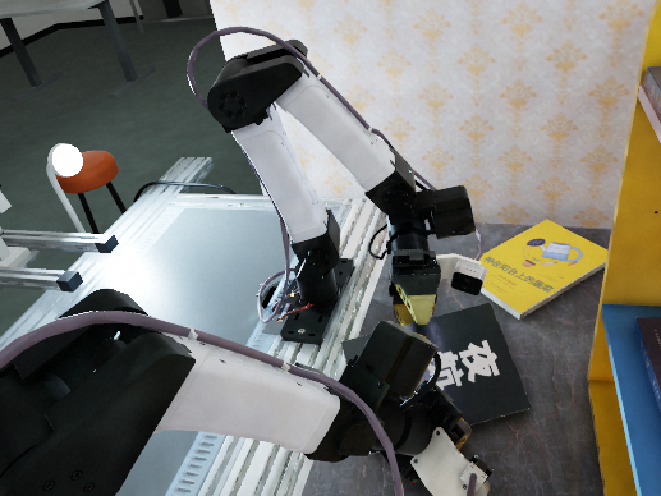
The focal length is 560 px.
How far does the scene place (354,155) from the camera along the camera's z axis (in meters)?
0.74

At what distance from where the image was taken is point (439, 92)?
3.241ft

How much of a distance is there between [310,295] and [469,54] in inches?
19.02

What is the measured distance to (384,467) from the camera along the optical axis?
0.67m

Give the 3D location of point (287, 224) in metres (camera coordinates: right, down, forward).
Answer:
(-0.063, -0.034, 0.817)

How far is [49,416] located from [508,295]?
0.70 meters

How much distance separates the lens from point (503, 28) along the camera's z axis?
2.925 ft

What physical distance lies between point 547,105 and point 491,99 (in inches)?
3.71

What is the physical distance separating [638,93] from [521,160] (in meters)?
0.54

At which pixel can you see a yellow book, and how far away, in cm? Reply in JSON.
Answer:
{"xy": [556, 269], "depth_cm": 88.2}

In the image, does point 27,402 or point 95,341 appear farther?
point 95,341

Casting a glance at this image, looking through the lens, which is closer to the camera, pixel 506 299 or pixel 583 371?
pixel 583 371

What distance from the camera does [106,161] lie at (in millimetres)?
2347

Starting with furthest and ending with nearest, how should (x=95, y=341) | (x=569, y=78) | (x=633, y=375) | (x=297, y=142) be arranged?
(x=297, y=142), (x=569, y=78), (x=633, y=375), (x=95, y=341)

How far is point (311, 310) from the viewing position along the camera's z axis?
0.91m

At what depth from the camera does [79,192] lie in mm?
2313

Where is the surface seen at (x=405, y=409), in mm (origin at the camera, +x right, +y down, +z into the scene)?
(77, 165, 567)

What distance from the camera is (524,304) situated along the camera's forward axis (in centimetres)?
83.0
